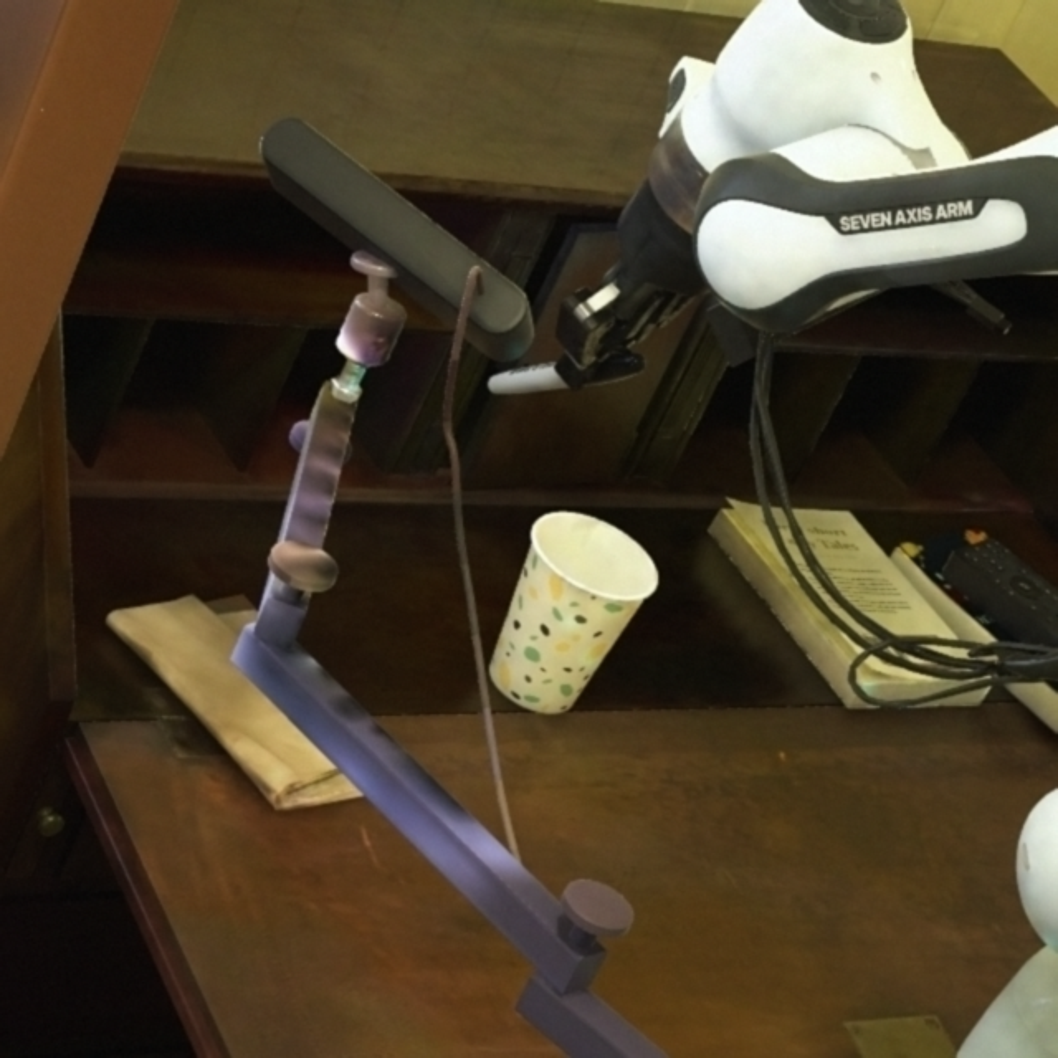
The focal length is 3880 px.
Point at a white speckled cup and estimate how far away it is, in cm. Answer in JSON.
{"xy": [590, 572], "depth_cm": 256.0}
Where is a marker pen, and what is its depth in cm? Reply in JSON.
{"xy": [541, 374], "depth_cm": 246.6}
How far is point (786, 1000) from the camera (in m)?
2.449
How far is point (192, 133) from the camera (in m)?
2.441
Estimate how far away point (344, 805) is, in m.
2.389
